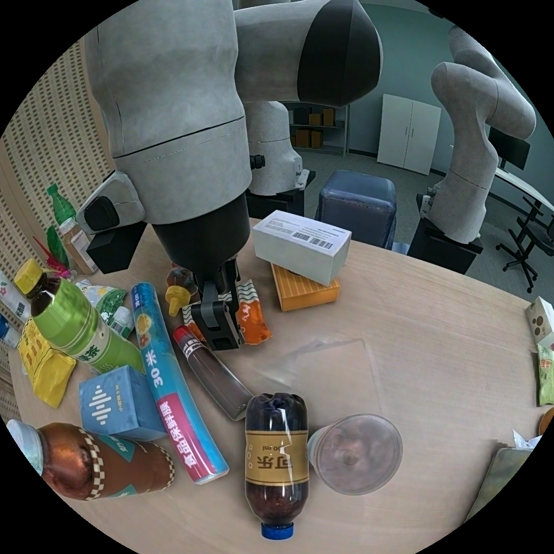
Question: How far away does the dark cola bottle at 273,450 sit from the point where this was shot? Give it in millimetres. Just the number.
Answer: 132

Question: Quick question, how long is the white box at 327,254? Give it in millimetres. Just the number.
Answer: 138

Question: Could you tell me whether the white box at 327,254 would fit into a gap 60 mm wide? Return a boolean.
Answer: false

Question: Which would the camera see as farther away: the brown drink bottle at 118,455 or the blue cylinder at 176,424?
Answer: blue cylinder

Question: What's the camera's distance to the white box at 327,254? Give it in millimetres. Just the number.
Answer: 242

